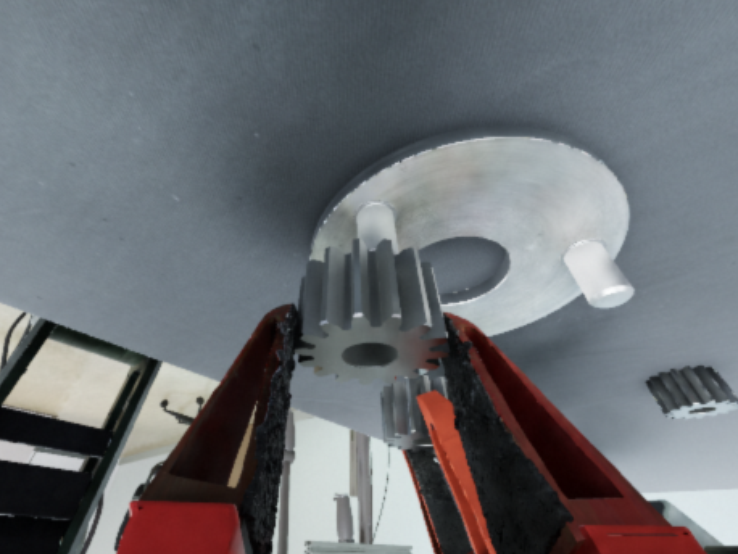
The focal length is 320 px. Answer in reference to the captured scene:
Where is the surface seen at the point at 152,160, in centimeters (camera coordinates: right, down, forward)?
(-8.3, -4.4, 11.0)

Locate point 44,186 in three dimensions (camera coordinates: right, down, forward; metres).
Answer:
(-0.134, -0.037, 0.114)

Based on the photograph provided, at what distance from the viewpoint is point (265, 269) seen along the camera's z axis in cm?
16.1

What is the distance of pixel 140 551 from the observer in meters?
0.034

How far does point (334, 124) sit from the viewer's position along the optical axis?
0.106m

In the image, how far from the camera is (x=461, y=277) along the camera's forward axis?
0.572ft

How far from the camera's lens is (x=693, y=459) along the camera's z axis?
525 millimetres

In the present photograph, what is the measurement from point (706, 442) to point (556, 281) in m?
0.458

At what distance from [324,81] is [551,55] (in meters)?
0.065

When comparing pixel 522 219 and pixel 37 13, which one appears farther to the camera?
pixel 522 219

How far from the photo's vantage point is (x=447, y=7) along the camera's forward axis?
85 mm

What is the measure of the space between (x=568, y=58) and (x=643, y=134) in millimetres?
43

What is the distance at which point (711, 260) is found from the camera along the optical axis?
17.3 cm

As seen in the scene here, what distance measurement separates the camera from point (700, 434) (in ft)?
1.367

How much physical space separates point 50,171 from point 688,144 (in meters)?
0.233

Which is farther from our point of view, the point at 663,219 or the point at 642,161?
the point at 663,219

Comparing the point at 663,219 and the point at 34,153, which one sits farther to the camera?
the point at 663,219
